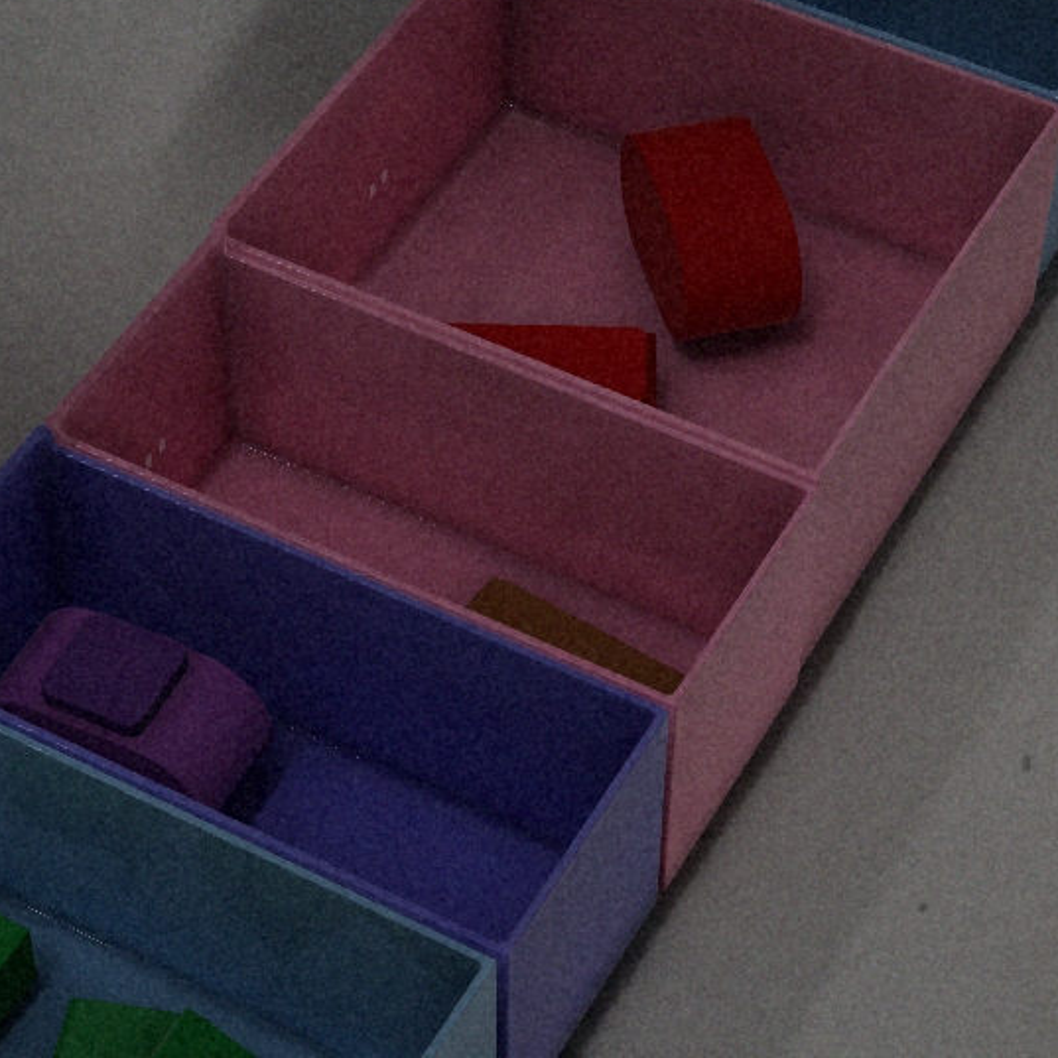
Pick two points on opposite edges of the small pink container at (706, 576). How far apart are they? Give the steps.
Actual span ≈ 18.2 cm
Opposite edges: (176, 272), (775, 717)
Span in pixels = √((775 - 176)² + (717 - 272)²) = 746 px
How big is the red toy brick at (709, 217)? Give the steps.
Actual span ≈ 5.9 cm
Opposite edges: (692, 122), (730, 332)
Span in pixels = √((730 - 692)² + (332 - 122)²) = 213 px
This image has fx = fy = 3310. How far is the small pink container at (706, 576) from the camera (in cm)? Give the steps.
Distance from the camera = focal length × actual span / span in pixels = 3310 × 18.2 / 746 = 80.8 cm
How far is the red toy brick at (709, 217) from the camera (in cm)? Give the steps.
Distance from the camera = focal length × actual span / span in pixels = 3310 × 5.9 / 213 = 91.7 cm
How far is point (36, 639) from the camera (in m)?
0.78
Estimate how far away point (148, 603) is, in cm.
80.1
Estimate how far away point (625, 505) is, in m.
0.80
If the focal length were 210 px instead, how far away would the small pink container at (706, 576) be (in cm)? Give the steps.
Distance from the camera = focal length × actual span / span in pixels = 210 × 18.2 / 746 = 5.1 cm
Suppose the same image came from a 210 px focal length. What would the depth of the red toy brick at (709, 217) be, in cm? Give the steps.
Distance from the camera = focal length × actual span / span in pixels = 210 × 5.9 / 213 = 5.8 cm
